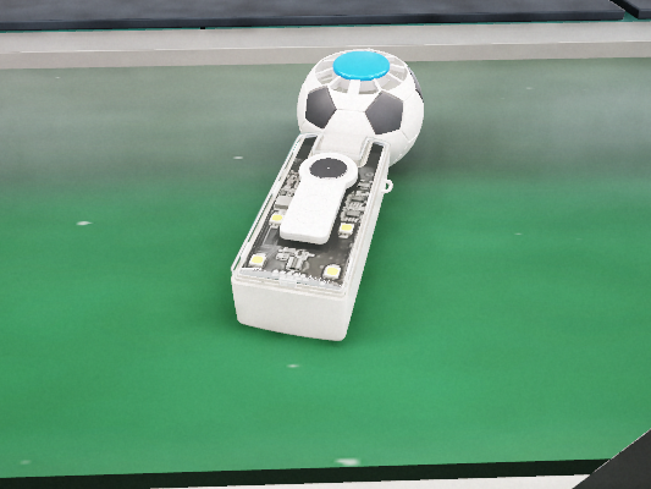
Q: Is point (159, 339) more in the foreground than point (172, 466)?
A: no
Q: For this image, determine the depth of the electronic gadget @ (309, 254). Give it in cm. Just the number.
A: 22.1
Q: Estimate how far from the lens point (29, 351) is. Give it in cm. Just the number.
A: 22.5
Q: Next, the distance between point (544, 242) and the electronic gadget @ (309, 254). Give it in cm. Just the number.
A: 12.1
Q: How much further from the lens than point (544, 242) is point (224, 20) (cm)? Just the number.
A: 19.9
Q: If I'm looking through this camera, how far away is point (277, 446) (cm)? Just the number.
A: 19.5
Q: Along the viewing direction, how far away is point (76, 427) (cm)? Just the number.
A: 19.9
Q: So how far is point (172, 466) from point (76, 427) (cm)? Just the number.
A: 3.7
